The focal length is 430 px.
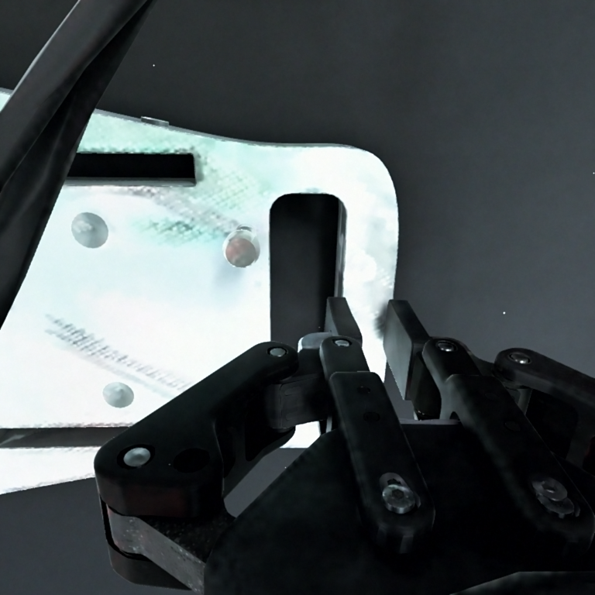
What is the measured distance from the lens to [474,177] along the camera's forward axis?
0.574 ft

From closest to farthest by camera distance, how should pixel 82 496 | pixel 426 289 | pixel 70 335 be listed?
pixel 70 335
pixel 426 289
pixel 82 496

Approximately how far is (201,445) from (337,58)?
0.460 ft

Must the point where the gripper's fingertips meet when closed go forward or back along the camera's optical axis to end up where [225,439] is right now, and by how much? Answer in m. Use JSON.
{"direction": "back", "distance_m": 0.066}

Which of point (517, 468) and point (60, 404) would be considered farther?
point (60, 404)

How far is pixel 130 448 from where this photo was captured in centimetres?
8.2

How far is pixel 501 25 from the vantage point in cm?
15.5

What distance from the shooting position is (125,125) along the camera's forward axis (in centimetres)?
14.2

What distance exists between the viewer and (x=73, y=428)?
7.92 inches

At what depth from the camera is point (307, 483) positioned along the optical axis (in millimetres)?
78

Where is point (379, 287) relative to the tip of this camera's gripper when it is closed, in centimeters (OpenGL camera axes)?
(0.5, 1.3, 0.3)

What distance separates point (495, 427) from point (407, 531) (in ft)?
0.106

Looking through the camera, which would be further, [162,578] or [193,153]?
[193,153]

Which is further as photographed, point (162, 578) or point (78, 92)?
point (162, 578)

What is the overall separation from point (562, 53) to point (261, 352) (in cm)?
15.5

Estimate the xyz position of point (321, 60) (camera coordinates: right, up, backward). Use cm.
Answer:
(0.9, 8.5, -15.7)

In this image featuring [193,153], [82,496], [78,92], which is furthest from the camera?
[82,496]

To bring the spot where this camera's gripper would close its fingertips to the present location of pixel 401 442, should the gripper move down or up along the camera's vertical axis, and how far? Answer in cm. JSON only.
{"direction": "down", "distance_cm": 1.7}

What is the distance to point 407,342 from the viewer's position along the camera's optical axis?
13.8cm

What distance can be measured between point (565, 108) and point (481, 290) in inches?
3.05

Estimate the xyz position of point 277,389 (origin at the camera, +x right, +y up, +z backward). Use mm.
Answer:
(-5, -24, -115)

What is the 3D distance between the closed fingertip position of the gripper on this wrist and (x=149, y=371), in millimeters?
90

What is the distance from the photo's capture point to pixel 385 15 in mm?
152

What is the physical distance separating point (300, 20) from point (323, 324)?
0.388ft

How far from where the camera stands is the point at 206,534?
0.075m

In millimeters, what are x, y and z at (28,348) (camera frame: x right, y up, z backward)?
(-106, -20, -170)

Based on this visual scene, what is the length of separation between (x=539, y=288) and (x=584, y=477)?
0.432 feet
